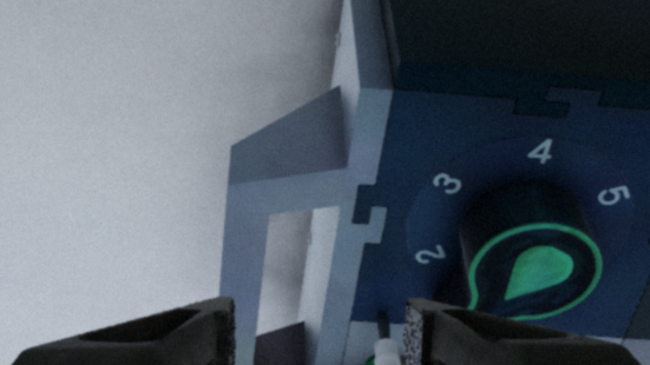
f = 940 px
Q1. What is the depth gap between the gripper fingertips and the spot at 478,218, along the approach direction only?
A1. 0.102 m.

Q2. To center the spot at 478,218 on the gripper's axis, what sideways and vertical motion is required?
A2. Right: 0.052 m and down: 0.018 m.

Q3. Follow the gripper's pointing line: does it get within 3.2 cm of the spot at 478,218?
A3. Nope.

